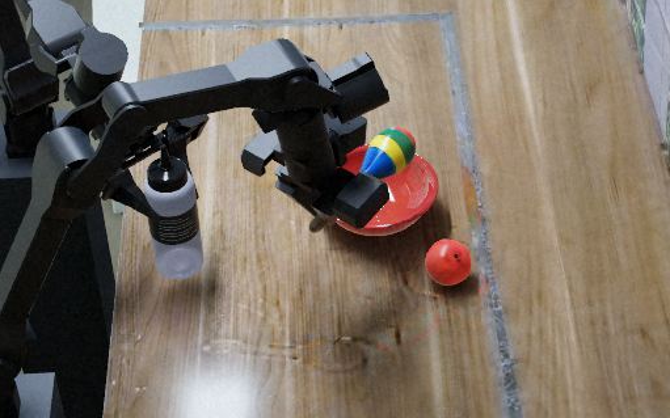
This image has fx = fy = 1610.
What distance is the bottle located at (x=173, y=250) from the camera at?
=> I'd say 1.97 meters.
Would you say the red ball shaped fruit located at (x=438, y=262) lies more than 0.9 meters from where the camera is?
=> yes
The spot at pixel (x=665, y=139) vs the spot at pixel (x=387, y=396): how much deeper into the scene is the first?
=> by 0.31 meters
